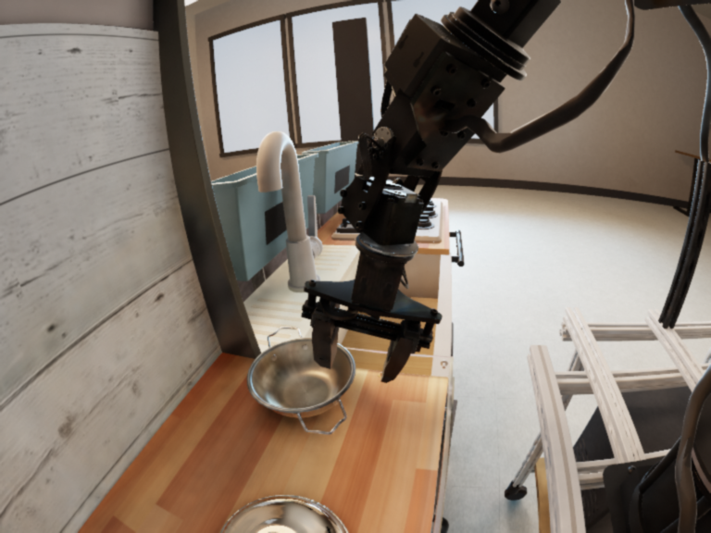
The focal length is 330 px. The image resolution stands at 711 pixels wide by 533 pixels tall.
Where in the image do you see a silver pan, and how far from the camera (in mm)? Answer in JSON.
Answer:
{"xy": [289, 391], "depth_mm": 287}

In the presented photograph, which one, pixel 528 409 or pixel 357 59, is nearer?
pixel 357 59

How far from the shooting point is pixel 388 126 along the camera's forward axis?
167mm

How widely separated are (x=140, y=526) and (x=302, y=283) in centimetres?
36.3

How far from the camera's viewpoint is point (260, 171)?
32.6cm

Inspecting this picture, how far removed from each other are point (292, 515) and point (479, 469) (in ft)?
2.258

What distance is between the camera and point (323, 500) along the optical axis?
186 millimetres

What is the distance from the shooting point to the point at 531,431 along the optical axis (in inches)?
28.64

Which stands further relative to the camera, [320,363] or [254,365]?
[254,365]

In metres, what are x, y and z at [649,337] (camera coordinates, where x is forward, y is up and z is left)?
(0.327, -0.101, -0.419)

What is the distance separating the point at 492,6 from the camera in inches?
3.90

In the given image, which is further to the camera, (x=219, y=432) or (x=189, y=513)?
(x=219, y=432)

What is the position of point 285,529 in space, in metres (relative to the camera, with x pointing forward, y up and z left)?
(0.154, -0.163, 0.043)

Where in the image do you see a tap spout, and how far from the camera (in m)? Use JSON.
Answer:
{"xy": [286, 171], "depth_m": 0.399}

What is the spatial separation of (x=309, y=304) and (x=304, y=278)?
22.3cm

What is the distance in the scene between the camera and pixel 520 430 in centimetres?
73.9

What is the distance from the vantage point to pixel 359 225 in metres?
0.192

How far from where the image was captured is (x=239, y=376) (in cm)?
30.8

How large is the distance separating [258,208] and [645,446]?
22.08 inches

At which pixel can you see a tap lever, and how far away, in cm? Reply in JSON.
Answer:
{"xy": [312, 218], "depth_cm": 49.5}
